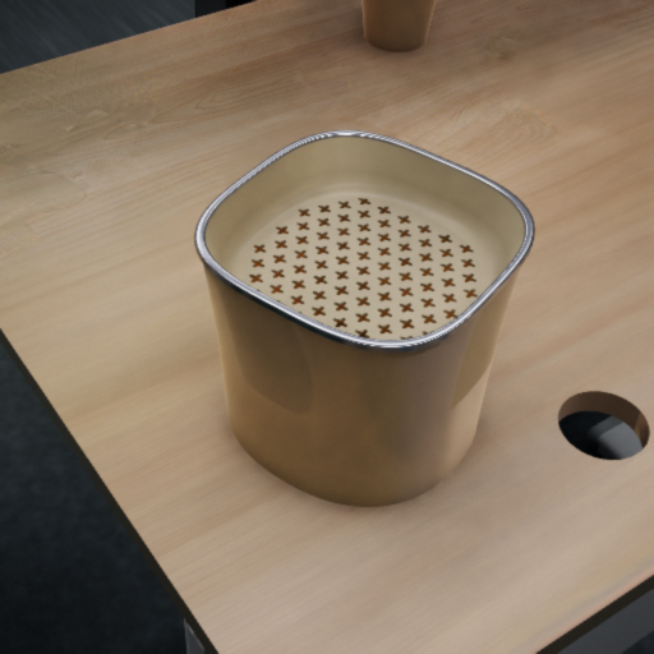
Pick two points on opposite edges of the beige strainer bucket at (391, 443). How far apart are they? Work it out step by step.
True span ≈ 13.2 cm
Edge pixels: (223, 385), (485, 387)
Span in the image = √((485 - 223)² + (387 - 385)²) = 262 px
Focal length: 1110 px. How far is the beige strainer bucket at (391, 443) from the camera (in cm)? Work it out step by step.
Depth = focal length × true span / span in the image = 1110 × 13.2 / 262 = 55.9 cm
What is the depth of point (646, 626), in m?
0.938
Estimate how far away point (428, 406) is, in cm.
51.8
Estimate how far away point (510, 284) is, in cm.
52.1
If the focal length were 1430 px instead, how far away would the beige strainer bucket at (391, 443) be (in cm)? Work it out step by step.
Depth = focal length × true span / span in the image = 1430 × 13.2 / 262 = 72.0 cm
